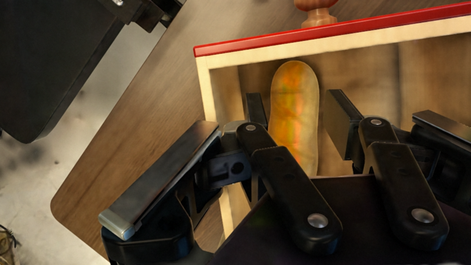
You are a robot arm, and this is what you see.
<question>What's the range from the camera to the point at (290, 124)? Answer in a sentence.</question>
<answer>From the lens, the point at (290, 124) is about 19.5 centimeters away.</answer>
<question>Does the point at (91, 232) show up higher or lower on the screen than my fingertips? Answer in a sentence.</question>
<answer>In the camera image, the point at (91, 232) appears lower than the fingertips.</answer>
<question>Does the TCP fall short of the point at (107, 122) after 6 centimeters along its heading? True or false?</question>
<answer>True</answer>
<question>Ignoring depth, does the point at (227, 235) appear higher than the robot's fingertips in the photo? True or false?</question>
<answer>False.</answer>
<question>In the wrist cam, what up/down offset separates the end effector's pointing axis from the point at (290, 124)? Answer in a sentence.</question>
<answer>To bring the jaws onto the point at (290, 124) vertically in the wrist view, the gripper should travel 1.9 centimeters down.</answer>
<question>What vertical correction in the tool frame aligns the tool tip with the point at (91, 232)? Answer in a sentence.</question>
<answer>In the gripper frame, the vertical correction needed to align with the point at (91, 232) is 14.9 centimeters down.</answer>
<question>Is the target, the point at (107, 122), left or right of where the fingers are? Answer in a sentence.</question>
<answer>To line up with the point at (107, 122), the gripper must shift left.</answer>
